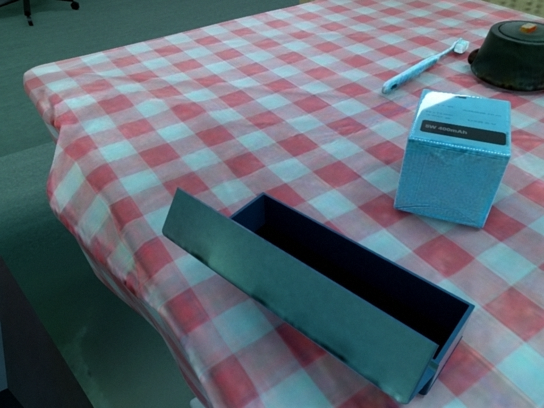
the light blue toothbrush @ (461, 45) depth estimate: 58.7 cm
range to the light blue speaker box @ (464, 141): 31.4 cm
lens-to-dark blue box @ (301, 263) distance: 21.3 cm
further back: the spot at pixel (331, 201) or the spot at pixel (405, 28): the spot at pixel (405, 28)
